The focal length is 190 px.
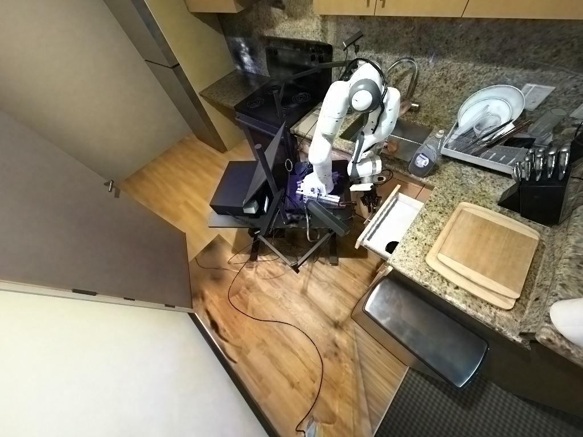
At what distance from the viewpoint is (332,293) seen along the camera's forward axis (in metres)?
1.650

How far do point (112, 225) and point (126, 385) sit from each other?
103.4cm

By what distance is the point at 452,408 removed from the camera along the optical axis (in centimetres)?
119.2

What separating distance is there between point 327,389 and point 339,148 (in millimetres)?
1737

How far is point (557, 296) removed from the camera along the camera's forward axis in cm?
63.8

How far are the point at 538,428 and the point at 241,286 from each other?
2.144 m

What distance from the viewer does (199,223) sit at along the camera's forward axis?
7.526 ft

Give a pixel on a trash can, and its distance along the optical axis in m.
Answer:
[419,334], 0.898 m

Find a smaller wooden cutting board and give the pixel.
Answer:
(495,254)

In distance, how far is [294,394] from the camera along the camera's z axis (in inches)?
53.16

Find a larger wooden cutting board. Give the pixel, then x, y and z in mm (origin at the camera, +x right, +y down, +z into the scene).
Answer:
(466, 285), at (731, 280, 781)

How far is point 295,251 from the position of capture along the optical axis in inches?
74.99

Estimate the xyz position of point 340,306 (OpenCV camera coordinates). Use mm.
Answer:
(419, 749, 1587)

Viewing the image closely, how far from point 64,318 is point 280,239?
1491mm

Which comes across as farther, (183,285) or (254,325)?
(183,285)

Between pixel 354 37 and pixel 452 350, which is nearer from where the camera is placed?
pixel 452 350

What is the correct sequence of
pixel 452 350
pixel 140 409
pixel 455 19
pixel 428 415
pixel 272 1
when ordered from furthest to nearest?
pixel 272 1 > pixel 428 415 > pixel 455 19 > pixel 452 350 > pixel 140 409

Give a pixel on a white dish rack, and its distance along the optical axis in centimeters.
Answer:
(463, 151), 102.4 centimeters

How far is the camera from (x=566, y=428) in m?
1.080

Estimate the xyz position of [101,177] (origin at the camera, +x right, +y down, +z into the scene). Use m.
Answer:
(-1.447, -0.310, 1.420)

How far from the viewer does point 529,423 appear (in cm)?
111.2

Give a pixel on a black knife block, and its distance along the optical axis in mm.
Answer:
(543, 207), 814 mm

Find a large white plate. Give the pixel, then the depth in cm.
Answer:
[518,107], 97.7 cm
